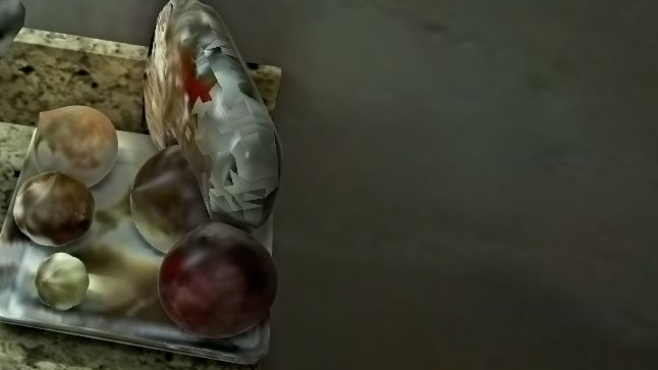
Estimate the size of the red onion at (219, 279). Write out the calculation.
Physical size ≈ 9.8 cm
Edges: (176, 323), (258, 241)
Apparent size = √((258 - 176)² + (323 - 241)²) = 116 px
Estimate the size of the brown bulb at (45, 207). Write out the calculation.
Physical size ≈ 6.9 cm
Edges: (15, 202), (93, 215)
Apparent size = √((93 - 15)² + (215 - 202)²) = 79 px
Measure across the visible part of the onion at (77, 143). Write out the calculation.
Physical size ≈ 7.6 cm
Edges: (35, 133), (117, 154)
Apparent size = √((117 - 35)² + (154 - 133)²) = 85 px
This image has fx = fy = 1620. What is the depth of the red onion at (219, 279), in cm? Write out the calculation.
Depth = focal length · physical size / apparent size = 1620 · 9.8 / 116 = 136.9 cm
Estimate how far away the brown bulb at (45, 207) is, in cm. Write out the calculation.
Depth = focal length · physical size / apparent size = 1620 · 6.9 / 79 = 141.5 cm
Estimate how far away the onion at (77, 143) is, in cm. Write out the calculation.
Depth = focal length · physical size / apparent size = 1620 · 7.6 / 85 = 144.8 cm
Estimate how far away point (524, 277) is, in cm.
172.4
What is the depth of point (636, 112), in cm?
155.7
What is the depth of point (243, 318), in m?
1.358
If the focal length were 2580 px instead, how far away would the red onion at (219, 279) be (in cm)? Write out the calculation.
Depth = focal length · physical size / apparent size = 2580 · 9.8 / 116 = 218.0 cm
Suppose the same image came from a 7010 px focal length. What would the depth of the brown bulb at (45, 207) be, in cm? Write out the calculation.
Depth = focal length · physical size / apparent size = 7010 · 6.9 / 79 = 612.3 cm
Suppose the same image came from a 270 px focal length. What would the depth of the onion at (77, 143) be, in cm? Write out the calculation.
Depth = focal length · physical size / apparent size = 270 · 7.6 / 85 = 24.1 cm
